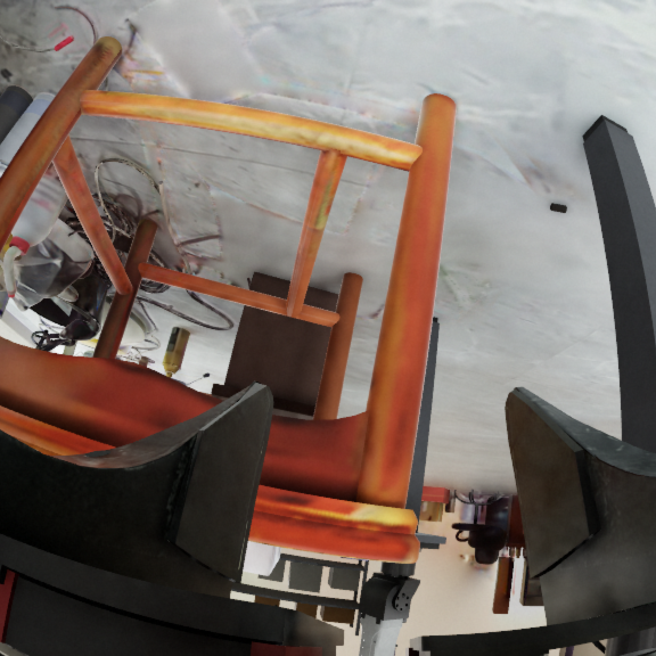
I need to know whether the wooden chair at (79,411) is less than 100mm from the hand's fingertips.

No

I need to know whether the spot at (268,51) is less than 1000mm from the hand's fingertips.

Yes

